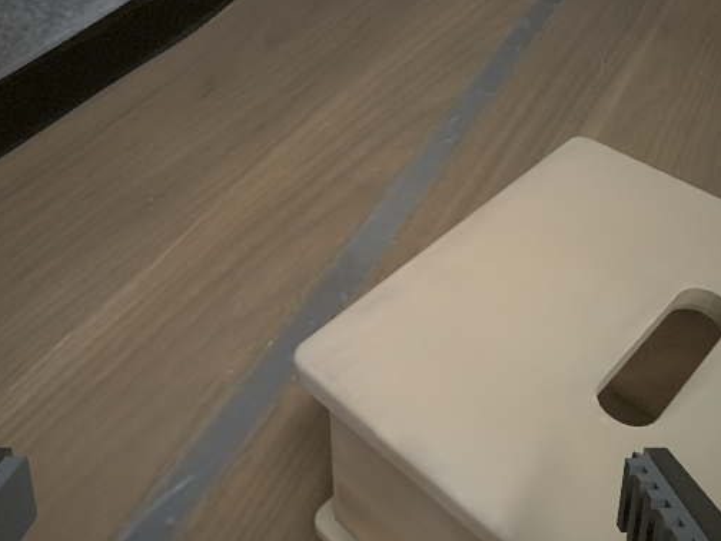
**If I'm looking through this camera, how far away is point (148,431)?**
I'd say 30.1 cm.

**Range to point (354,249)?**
Roughly 38.1 cm.

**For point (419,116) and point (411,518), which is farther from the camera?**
I think point (419,116).

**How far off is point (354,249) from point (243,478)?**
Straight line: 14.3 cm.

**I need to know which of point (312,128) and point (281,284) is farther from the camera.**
It would be point (312,128).

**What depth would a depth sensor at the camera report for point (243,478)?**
Depth: 28.5 cm.

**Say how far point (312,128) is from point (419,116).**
Roughly 7.4 cm.

